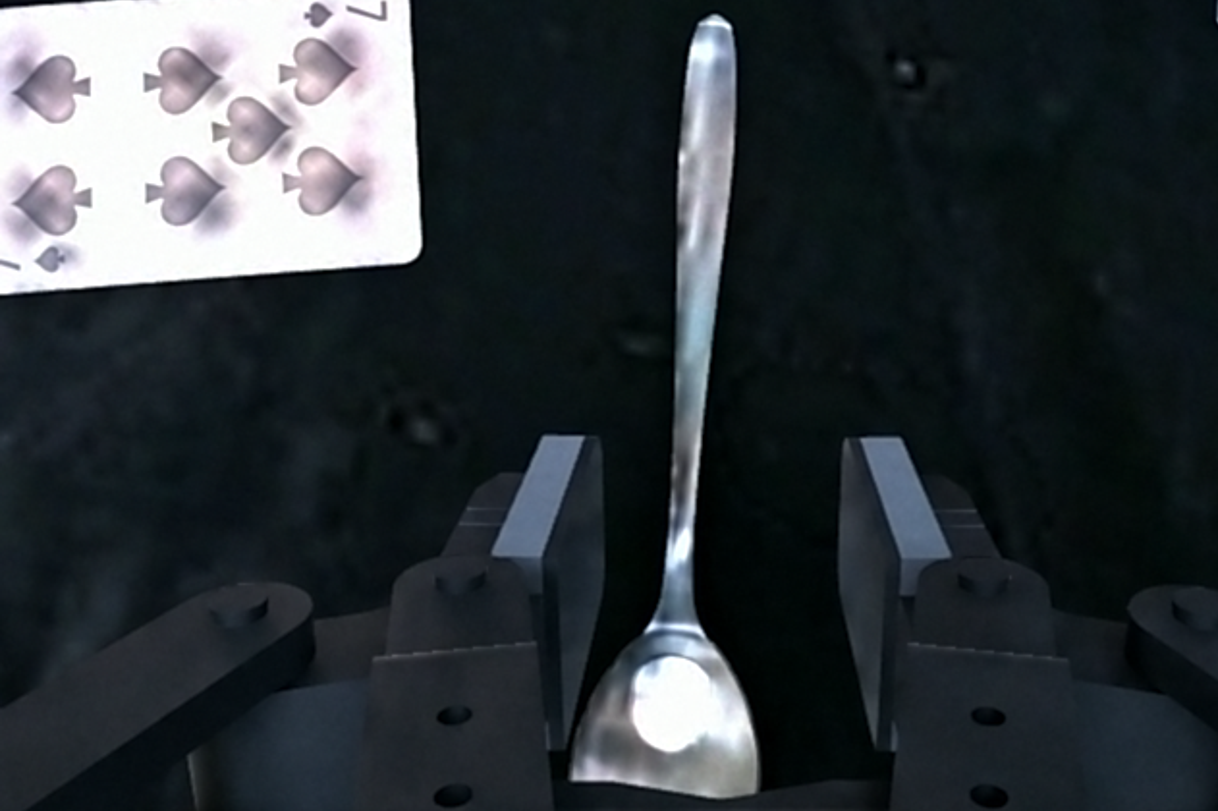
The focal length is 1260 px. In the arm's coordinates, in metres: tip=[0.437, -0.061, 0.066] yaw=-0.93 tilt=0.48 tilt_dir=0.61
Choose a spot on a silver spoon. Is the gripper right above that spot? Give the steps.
Silver spoon: pixel (645, 711)
Going straight down, the gripper lands at: (714, 548)
Offset right in the image ≈ -0.013 m
Offset up in the image ≈ -0.029 m
Image right, in the arm's axes = (cos(yaw), sin(yaw)) = (cos(-0.93), sin(-0.93)) = (0.598, -0.802)
Image up, in the arm's axes = (-sin(yaw), cos(yaw)) = (0.802, 0.598)
Move = offset right × image right + offset up × image up = -0.013 × (0.598, -0.802) + (-0.029) × (0.802, 0.598) = (-0.031, -0.007) m
Target = tip + move = (0.437, -0.061) + (-0.031, -0.007) = (0.406, -0.068) m
Length of the move = √((-0.031)² + (-0.007)²) = 0.032 m
Lined up (within 0.02 m)? 0.032 ≥ 0.02, so no
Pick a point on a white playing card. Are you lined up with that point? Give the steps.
White playing card: pixel (95, 116)
Going straight down, the gripper lands at: (714, 548)
Offset right in the image ≈ -0.119 m
Offset up in the image ≈ 0.081 m
Image right, in the arm's axes = (cos(yaw), sin(yaw)) = (cos(-0.93), sin(-0.93)) = (0.598, -0.802)
Image up, in the arm's axes = (-sin(yaw), cos(yaw)) = (0.802, 0.598)
Move = offset right × image right + offset up × image up = -0.119 × (0.598, -0.802) + 0.081 × (0.802, 0.598) = (-0.006, 0.144) m
Target = tip + move = (0.437, -0.061) + (-0.006, 0.144) = (0.431, 0.083) m
Length of the move = √((-0.006)² + 0.144²) = 0.144 m
Lined up (within 0.02 m)? 0.144 ≥ 0.02, so no
